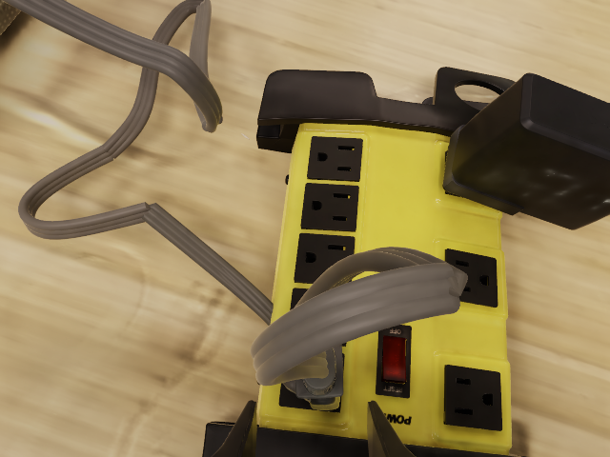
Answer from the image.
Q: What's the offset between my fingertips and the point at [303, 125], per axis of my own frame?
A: Left: 3 millimetres, up: 107 millimetres and forward: 121 millimetres
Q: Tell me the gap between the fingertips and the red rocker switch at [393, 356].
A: Approximately 65 millimetres
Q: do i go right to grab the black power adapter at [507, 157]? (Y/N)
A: Y
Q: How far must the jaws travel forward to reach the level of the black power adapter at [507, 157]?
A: Approximately 57 millimetres
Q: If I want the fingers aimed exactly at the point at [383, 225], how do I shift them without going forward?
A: Right: 37 millimetres and up: 55 millimetres
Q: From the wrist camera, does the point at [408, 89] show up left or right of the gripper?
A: Right
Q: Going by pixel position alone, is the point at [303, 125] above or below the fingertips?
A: Above
